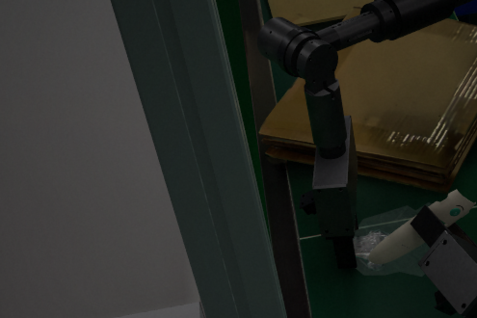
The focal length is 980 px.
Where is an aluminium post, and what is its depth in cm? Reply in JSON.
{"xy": [191, 31], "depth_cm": 41.3}
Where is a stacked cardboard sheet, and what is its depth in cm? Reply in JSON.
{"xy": [362, 172], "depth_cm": 148.3}
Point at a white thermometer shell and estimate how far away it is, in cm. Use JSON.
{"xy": [398, 246], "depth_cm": 107.1}
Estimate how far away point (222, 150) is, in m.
0.453
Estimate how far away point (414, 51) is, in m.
1.636
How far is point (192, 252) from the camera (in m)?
0.490
